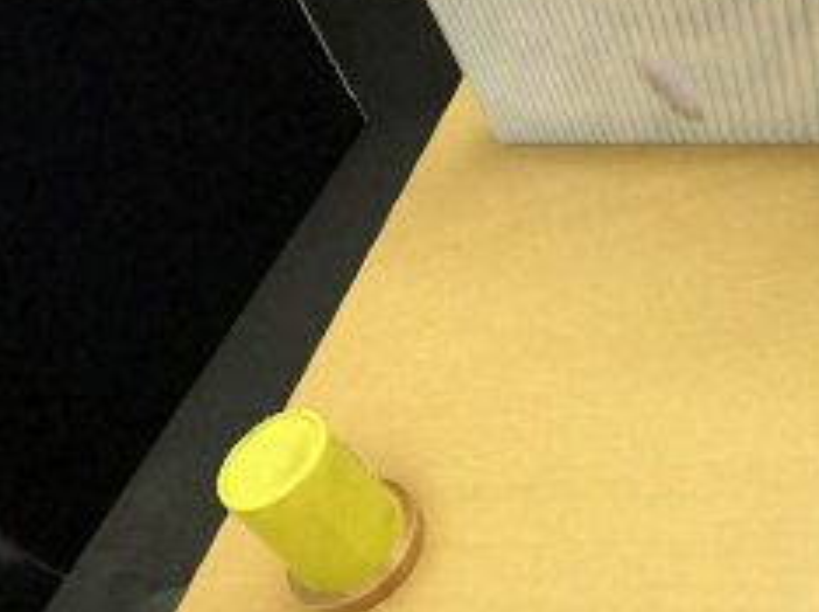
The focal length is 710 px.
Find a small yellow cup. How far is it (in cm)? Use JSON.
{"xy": [334, 533], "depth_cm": 21.7}
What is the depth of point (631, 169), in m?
0.35
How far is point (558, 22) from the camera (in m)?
0.33
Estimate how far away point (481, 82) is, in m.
0.40
